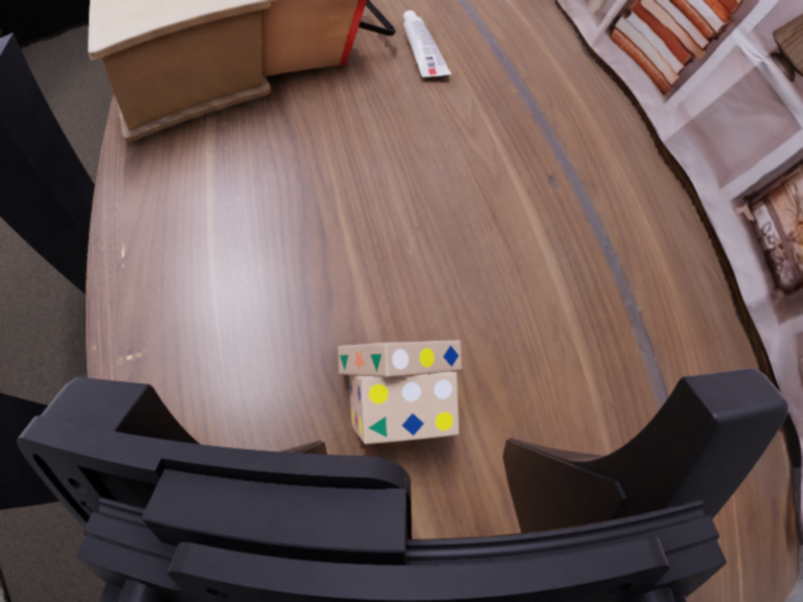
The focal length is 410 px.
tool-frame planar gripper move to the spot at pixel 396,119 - Left 1.5 centimetres, then up 9.9 centimetres.
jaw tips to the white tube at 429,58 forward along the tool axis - 38.0 centimetres.
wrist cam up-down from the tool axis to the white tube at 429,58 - Up 16.8 centimetres.
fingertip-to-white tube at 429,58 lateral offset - Right 1.9 centimetres.
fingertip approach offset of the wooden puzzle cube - 5.8 centimetres.
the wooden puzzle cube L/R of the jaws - Left.
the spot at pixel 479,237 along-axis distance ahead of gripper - 22.2 centimetres.
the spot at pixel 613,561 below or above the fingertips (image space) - Below.
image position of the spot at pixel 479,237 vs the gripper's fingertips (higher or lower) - Higher.
